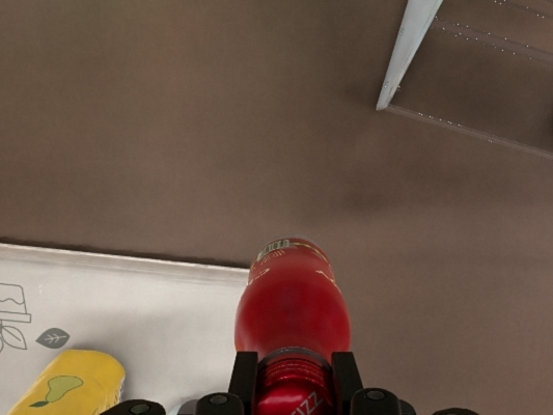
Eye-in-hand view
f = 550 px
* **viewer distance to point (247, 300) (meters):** 0.226
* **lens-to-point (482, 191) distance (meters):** 0.472
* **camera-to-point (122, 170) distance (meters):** 0.466
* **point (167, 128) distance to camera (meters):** 0.463
